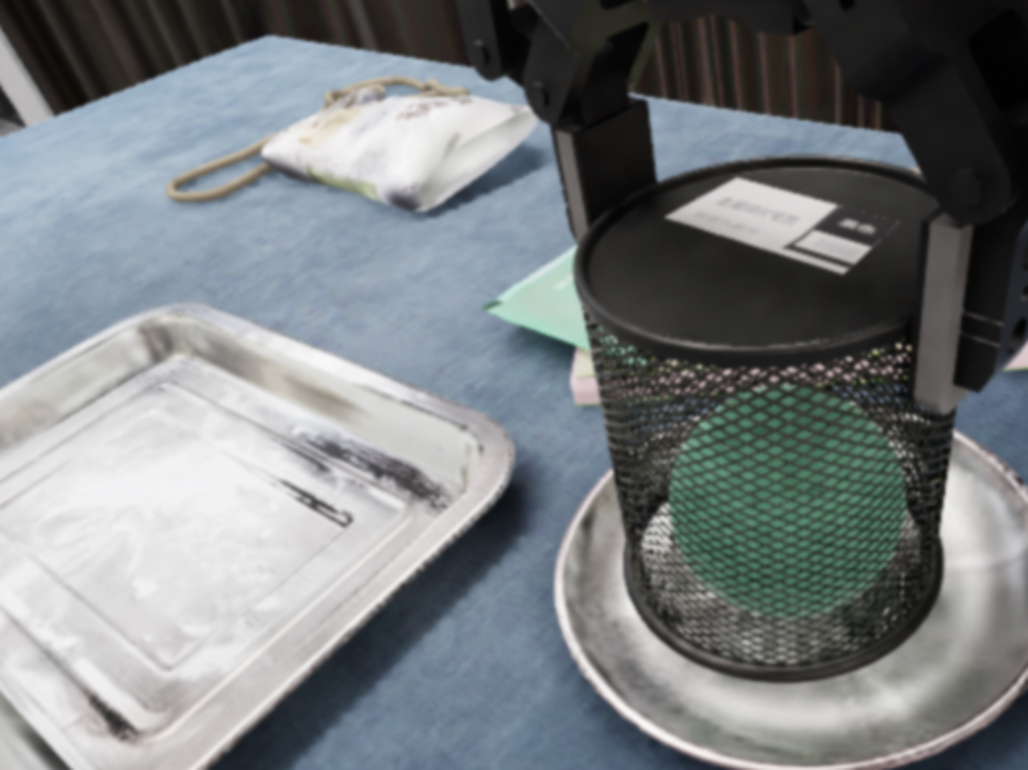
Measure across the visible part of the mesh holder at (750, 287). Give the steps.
Actual span ≈ 12.6 cm
Opposite edges: (748, 158), (794, 682)
Apparent span = sqrt((794 - 748)^2 + (682 - 158)^2) = 526 px
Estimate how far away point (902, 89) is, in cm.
12.0
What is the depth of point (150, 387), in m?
0.39
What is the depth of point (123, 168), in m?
0.62
